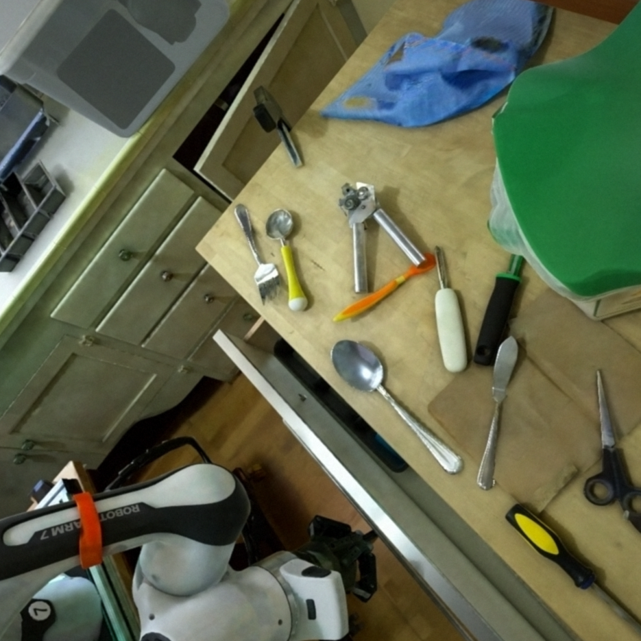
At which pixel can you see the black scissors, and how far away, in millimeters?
(612, 483), 494 millimeters

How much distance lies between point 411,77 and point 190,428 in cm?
154.0

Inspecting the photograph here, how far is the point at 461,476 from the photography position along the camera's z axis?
0.567m

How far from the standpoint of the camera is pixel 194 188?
127.3 centimetres

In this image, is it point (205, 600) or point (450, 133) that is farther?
point (450, 133)

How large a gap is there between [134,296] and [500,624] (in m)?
1.128

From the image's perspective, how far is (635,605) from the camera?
18.20 inches

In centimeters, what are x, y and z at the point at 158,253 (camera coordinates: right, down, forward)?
(-43.0, -17.7, 129.9)

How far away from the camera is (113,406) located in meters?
1.546

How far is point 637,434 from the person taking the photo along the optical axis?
50.3 centimetres

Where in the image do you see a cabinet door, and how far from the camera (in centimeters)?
[88,400], 146.0 centimeters

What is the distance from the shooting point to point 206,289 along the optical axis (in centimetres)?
149.2

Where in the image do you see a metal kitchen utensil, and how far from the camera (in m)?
(369, 206), 0.696 m

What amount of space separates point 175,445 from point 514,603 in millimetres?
514

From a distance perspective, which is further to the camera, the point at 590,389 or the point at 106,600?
the point at 106,600

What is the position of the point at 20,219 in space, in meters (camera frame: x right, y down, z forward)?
(-0.698, -0.234, 1.148)

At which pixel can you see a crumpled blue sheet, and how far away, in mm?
(484, 41), 679 mm

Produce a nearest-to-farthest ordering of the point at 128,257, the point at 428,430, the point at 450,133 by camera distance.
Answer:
1. the point at 428,430
2. the point at 450,133
3. the point at 128,257

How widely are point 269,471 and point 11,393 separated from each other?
81.7cm

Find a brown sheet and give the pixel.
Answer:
(539, 390)

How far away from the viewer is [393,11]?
83.8 cm

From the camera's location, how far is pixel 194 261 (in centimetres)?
139.4

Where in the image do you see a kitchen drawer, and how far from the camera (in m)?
(158, 216), 1.236 m
